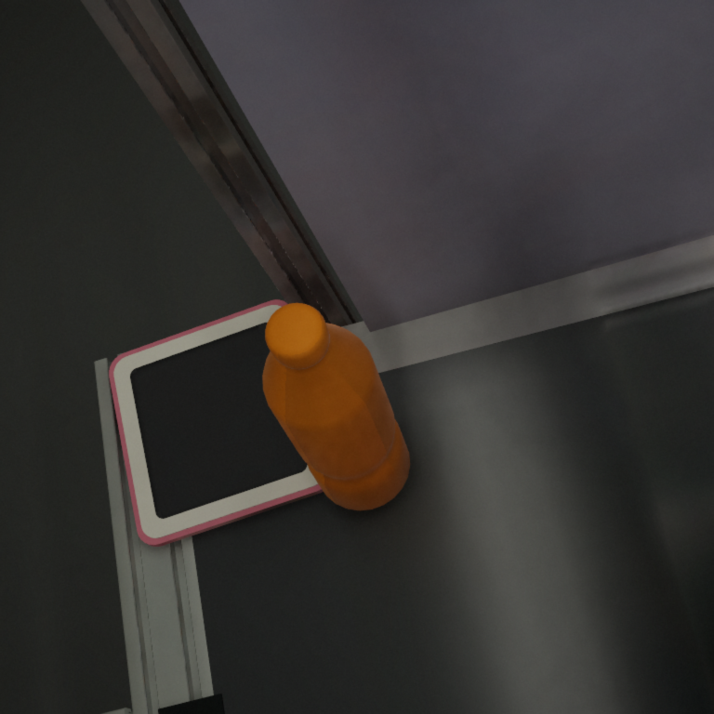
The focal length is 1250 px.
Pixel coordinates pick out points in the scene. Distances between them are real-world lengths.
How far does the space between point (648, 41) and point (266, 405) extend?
364mm

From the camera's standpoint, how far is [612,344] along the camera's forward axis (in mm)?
829

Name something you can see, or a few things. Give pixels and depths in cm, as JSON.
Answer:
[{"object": "orange drink bottle", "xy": [356, 409], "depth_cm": 67.7}]

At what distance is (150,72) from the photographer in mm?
629

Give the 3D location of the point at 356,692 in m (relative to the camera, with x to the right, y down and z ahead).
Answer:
(0.000, 0.211, 0.785)

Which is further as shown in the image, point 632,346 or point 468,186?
point 632,346

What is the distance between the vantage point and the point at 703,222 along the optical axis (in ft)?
2.70

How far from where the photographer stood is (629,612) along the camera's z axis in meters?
0.76

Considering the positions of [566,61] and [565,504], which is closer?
[566,61]

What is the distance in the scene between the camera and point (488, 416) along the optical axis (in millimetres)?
832

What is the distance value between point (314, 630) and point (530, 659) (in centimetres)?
14.0

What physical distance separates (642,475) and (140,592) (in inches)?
13.70

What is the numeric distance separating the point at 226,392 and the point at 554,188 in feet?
0.91

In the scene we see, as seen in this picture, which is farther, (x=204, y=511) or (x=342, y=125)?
(x=204, y=511)

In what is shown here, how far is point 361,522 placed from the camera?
0.83 metres

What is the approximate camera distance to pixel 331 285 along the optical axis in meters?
0.88

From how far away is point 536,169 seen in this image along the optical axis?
0.74 meters

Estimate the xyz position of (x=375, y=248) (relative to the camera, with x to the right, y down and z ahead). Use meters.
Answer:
(0.011, -0.068, 0.784)
